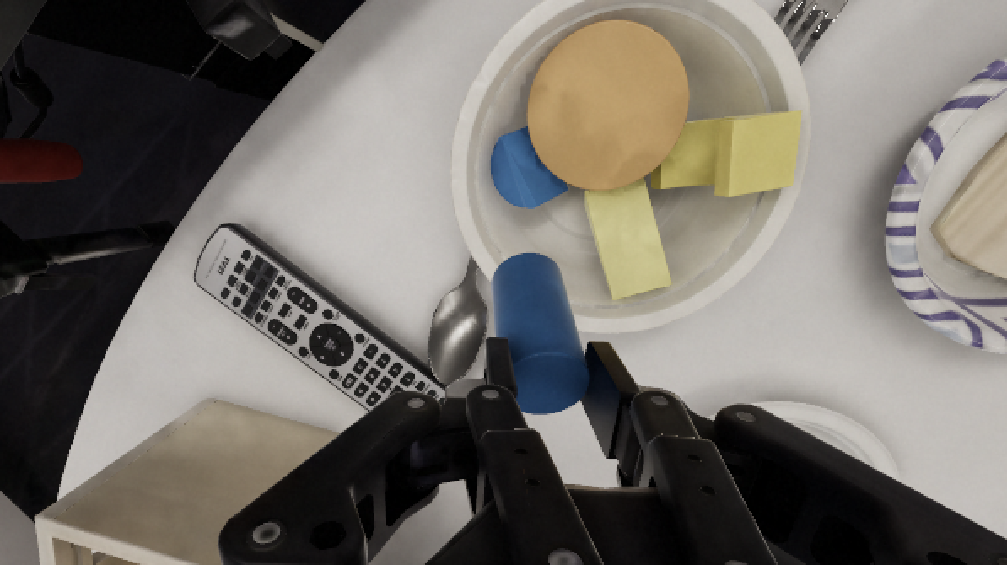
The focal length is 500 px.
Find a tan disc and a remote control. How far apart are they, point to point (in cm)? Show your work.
Tan disc: at (626, 75), depth ≈ 22.2 cm
Remote control: at (248, 272), depth ≈ 31.4 cm
Offset across the image ≈ 21.8 cm
Depth offset = 31.4 − 22.2 = 9.2 cm
Distance = √(offset across the image² + depth offset²) = √(21.8² + 9.2²) = 23.7 cm
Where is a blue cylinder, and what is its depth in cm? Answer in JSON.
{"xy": [547, 334], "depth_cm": 16.0}
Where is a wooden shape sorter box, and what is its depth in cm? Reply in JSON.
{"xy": [139, 501], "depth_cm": 27.2}
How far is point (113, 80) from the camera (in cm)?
106.2
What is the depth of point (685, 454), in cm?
9.6
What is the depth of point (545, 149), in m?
0.251
